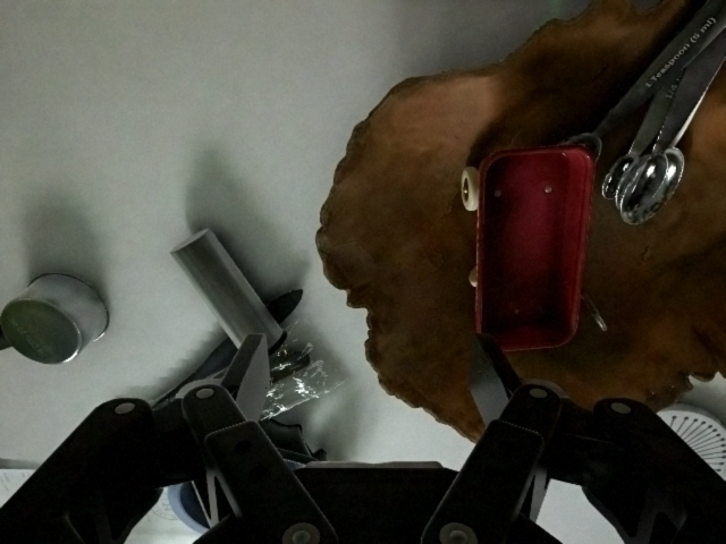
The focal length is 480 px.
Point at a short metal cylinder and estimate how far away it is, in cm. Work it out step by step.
Position in the image: (52, 311)
Edge pixels: (21, 291), (80, 353)
Size in the image = √((80 - 21)² + (353 - 291)²) = 86 px
Actual size ≈ 5.0 cm
Depth = focal length · actual size / size in the image = 480 · 5.0 / 86 = 27.9 cm
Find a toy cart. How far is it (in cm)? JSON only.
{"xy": [537, 299], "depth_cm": 25.0}
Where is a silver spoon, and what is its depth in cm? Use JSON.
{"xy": [699, 61], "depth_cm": 20.0}
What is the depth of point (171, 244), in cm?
29.4
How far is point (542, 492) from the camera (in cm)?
11.8
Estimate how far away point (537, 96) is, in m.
0.222
